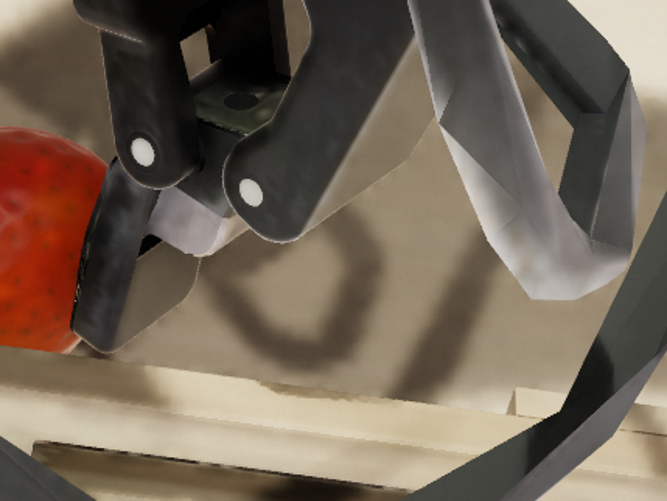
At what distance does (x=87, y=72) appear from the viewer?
600mm

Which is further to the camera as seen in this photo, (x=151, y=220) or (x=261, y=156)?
(x=151, y=220)

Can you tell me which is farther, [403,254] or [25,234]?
[403,254]

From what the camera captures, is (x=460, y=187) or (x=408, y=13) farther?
(x=460, y=187)

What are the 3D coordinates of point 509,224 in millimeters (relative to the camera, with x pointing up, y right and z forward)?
(2, 12, 237)

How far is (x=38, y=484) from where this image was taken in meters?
0.238

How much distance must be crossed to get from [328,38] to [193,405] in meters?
0.071

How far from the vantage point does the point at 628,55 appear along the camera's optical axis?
63.3cm

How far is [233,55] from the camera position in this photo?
1.587 feet

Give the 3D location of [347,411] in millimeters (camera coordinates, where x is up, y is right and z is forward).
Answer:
(-23, 2, 489)

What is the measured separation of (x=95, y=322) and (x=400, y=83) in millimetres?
80

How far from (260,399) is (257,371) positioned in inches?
2.76

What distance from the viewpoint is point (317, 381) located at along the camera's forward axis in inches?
21.98

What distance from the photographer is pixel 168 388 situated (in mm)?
485

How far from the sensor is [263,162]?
45.6 cm

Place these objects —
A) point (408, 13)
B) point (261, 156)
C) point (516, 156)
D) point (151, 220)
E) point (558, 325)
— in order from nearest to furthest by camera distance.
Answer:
point (516, 156), point (408, 13), point (261, 156), point (151, 220), point (558, 325)

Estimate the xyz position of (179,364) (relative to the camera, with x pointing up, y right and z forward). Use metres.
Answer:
(-0.018, -0.025, 0.555)

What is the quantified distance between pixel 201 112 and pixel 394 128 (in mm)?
29

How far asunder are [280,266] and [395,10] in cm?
15.4

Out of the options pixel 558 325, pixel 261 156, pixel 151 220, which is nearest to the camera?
pixel 261 156

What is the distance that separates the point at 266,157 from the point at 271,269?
12.0cm

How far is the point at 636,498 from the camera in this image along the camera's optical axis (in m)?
0.495

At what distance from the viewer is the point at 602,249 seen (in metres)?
0.274
